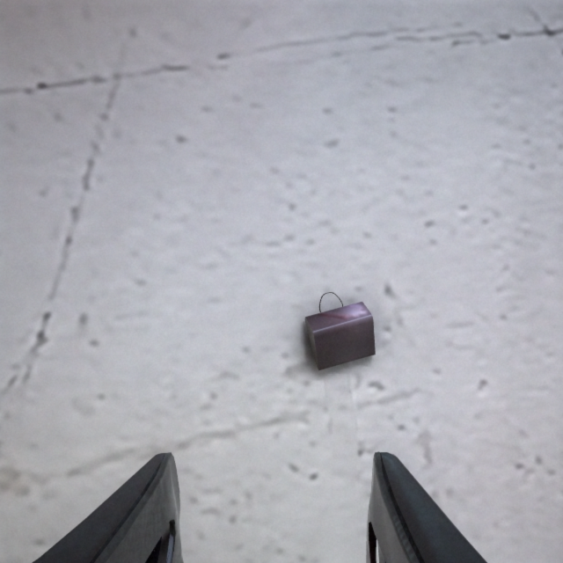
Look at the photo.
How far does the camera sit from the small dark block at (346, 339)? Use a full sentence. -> Relative to the camera, the small dark block at (346, 339) sits at a depth of 154 millimetres.
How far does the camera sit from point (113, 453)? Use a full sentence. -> Relative to the camera, point (113, 453) sits at a depth of 155 millimetres.
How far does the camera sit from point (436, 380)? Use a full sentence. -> Relative to the camera, point (436, 380) sits at a depth of 166 millimetres.
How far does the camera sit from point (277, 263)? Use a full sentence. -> Relative to the camera, point (277, 263) sits at a depth of 160 millimetres.
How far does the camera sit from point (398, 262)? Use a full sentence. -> Relative to the camera, point (398, 262) sits at a depth of 165 millimetres.
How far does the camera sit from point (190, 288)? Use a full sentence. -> Relative to the camera, point (190, 288) sits at a depth of 157 millimetres.
